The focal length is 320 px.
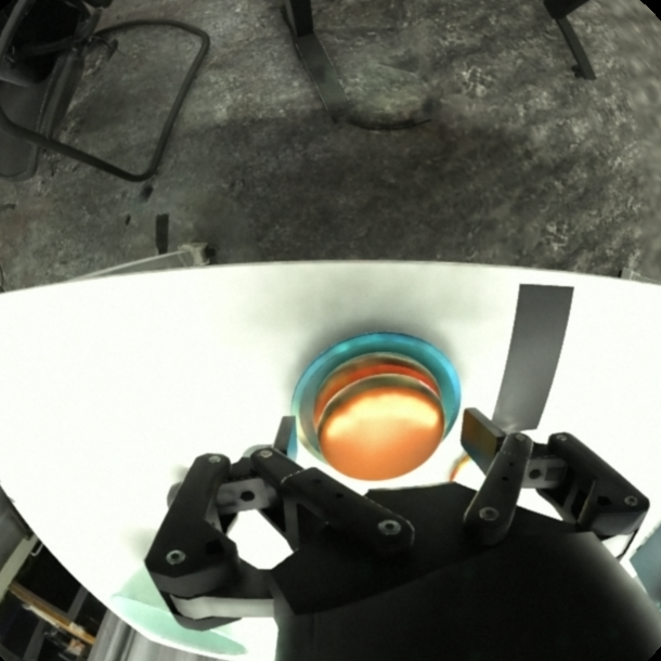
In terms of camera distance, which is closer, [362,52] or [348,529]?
[348,529]

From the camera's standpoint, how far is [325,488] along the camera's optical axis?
0.078m

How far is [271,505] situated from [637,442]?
1.248ft

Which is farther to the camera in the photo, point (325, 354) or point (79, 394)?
point (79, 394)

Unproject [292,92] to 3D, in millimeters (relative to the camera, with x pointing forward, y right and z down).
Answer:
(753, -112, -710)

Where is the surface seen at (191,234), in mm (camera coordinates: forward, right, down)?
(894, -435, -302)

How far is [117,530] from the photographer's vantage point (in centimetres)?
24.4

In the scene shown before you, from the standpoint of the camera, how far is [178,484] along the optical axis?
18.8cm

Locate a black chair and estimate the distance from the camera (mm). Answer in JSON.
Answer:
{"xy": [29, 135], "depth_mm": 311}

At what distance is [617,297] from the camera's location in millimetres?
161

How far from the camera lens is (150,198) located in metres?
0.848

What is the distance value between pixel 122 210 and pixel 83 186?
0.735 feet

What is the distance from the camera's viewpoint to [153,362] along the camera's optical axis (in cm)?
17.3

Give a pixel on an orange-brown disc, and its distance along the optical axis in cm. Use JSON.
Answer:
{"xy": [379, 418], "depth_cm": 14.0}

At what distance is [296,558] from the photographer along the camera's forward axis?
60 millimetres

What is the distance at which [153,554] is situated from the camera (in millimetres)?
52

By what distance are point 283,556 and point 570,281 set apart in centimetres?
32.3

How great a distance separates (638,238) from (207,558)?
1.671 meters

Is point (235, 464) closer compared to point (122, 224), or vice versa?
point (235, 464)
